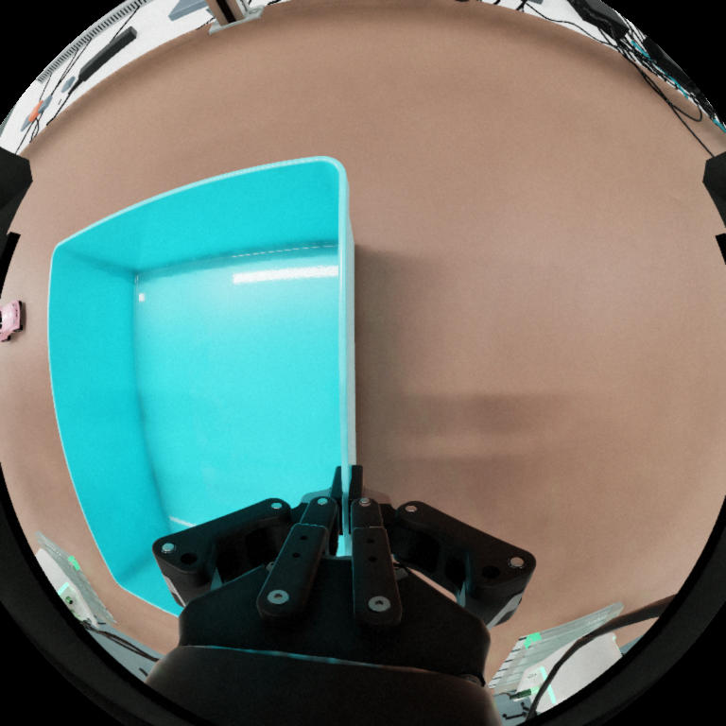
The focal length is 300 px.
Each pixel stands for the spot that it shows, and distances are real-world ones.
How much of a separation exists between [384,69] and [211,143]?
0.19 meters

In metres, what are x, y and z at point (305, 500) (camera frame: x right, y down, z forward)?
(-0.026, 0.062, 0.123)

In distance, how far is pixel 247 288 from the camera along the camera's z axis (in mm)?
225

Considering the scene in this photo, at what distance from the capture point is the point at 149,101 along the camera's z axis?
0.702 ft

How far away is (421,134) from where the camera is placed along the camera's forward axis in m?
0.21

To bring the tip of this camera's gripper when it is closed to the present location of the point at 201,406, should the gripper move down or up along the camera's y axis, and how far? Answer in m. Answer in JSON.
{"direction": "up", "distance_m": 0.027}

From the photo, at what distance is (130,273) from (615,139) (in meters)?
0.56

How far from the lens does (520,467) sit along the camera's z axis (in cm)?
23.6

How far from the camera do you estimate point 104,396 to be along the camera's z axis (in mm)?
202

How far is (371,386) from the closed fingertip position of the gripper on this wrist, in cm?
9.2

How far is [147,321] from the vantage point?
239mm

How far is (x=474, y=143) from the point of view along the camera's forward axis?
20.7 cm

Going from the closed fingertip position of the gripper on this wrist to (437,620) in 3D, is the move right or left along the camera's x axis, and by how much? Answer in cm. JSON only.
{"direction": "right", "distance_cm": 2.6}

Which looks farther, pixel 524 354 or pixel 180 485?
pixel 180 485

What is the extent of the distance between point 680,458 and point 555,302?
1.039ft

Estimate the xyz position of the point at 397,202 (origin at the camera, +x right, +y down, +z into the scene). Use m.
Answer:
(0.028, -0.131, 0.219)

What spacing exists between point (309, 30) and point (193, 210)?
1.044 feet

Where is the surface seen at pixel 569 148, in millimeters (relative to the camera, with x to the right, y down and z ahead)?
(212, -220, 198)

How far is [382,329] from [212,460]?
197 millimetres

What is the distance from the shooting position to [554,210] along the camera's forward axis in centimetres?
20.9

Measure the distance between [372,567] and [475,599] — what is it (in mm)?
33

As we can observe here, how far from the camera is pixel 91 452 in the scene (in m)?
0.18

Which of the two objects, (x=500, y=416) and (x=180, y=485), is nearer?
(x=500, y=416)

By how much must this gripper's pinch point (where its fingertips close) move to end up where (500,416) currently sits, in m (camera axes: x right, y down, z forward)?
(0.124, -0.021, 0.073)
